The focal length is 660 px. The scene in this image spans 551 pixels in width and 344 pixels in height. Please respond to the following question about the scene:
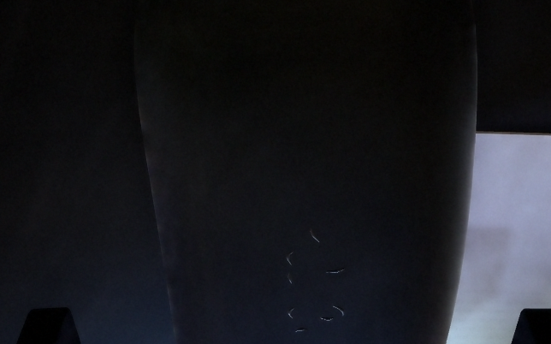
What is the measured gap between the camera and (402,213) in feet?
0.447

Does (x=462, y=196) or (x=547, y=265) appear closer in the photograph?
(x=462, y=196)

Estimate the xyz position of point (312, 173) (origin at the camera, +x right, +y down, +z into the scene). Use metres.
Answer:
(0.007, 0.000, 0.130)

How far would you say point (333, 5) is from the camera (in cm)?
11.6

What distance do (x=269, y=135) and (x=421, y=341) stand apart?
0.071 m

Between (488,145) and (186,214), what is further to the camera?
(488,145)

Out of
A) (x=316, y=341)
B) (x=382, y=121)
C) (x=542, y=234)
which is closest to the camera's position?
(x=382, y=121)

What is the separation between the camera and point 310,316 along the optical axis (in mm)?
153

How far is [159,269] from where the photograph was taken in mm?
213

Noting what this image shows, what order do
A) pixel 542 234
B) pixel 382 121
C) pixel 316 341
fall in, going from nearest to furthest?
pixel 382 121, pixel 316 341, pixel 542 234

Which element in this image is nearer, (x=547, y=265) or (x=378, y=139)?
(x=378, y=139)

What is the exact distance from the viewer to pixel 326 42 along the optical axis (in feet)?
0.387

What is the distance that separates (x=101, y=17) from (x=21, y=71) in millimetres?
28

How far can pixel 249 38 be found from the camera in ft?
0.390

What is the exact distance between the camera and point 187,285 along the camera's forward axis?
0.157 m

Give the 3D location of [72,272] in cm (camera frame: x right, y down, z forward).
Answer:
(-6.5, 3.2, 21.5)

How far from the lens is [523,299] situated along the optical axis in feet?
0.684

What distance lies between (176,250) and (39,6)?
6.9 centimetres

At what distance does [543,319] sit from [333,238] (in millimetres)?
43

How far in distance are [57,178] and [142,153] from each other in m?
0.027

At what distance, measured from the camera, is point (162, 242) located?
0.520ft

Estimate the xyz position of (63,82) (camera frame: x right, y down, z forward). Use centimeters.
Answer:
(-5.6, -2.3, 17.4)

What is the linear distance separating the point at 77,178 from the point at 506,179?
122mm
